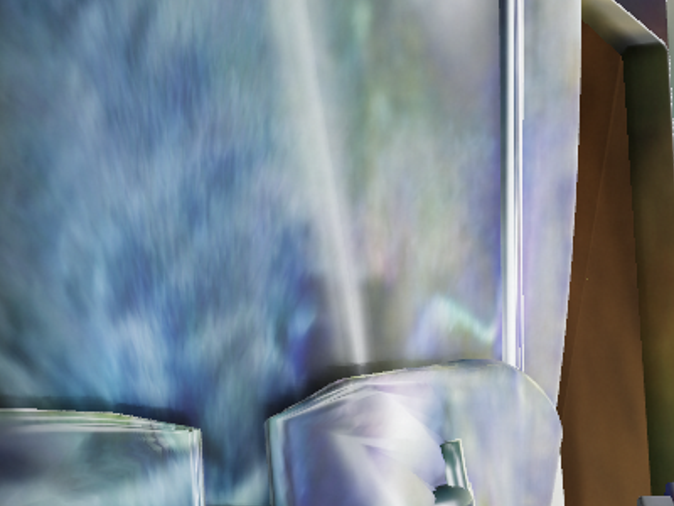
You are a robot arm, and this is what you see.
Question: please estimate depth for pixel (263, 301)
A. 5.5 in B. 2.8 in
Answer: A

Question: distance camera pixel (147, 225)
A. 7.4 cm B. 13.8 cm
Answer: B

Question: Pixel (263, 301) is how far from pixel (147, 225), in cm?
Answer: 1.3 cm

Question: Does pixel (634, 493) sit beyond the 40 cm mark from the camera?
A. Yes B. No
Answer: B

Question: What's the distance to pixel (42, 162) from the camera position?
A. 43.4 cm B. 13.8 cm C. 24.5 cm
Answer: B

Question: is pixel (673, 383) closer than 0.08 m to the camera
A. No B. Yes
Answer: A

